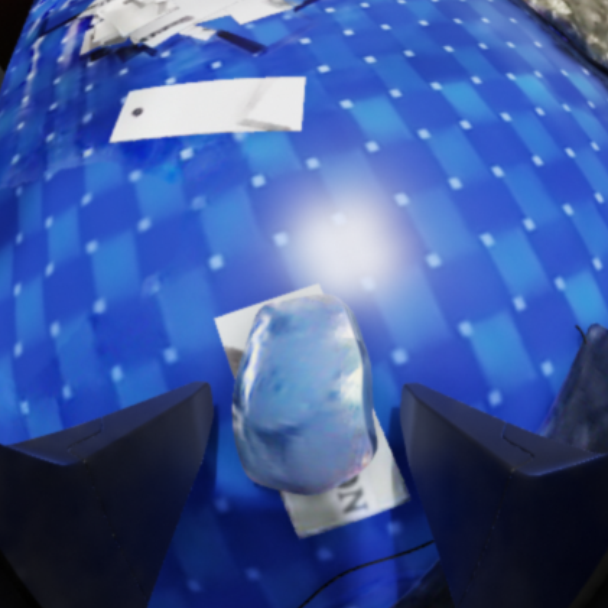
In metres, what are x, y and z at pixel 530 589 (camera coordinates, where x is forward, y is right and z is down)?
(0.033, 0.029, 0.038)

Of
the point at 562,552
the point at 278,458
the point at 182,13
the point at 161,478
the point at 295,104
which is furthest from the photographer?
the point at 182,13

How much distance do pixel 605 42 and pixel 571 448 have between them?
23.5 centimetres

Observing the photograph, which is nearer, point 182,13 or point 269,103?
point 269,103

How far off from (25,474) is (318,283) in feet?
0.305

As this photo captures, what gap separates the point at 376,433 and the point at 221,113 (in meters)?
0.127

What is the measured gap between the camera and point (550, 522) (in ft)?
0.106

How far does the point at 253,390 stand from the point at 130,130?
0.117 meters

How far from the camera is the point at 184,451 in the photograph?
0.075 m

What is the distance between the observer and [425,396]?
79mm

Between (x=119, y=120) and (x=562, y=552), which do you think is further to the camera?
(x=119, y=120)

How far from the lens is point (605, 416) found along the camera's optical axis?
9.1cm

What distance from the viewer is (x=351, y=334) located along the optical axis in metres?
0.098

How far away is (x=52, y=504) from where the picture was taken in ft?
0.120

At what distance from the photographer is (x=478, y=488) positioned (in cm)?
5.0

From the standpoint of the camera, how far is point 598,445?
3.46 inches

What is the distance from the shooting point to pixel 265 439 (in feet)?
0.290

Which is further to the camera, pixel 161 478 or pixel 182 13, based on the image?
pixel 182 13

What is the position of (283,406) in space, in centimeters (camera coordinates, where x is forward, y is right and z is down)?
(8.7, -0.5, 2.4)

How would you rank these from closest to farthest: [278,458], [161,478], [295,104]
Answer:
1. [161,478]
2. [278,458]
3. [295,104]

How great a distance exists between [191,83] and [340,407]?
0.466 feet

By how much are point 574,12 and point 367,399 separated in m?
0.245

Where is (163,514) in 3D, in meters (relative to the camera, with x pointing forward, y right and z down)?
(0.064, -0.029, 0.043)
